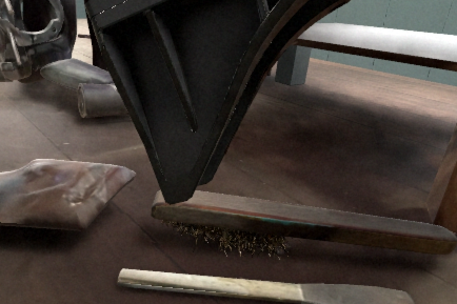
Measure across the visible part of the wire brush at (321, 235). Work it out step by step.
True size ≈ 27.6 cm
Edges: (151, 212), (448, 253)
Size in the image = √((448 - 151)² + (253 - 212)²) = 300 px
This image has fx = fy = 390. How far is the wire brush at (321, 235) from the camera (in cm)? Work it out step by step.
Depth = focal length × true size / size in the image = 390 × 27.6 / 300 = 35.9 cm
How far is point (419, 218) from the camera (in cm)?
45.6
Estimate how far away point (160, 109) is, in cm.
16.7
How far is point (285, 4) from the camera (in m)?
0.130
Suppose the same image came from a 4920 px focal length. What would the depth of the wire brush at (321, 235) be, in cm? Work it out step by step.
Depth = focal length × true size / size in the image = 4920 × 27.6 / 300 = 452.6 cm
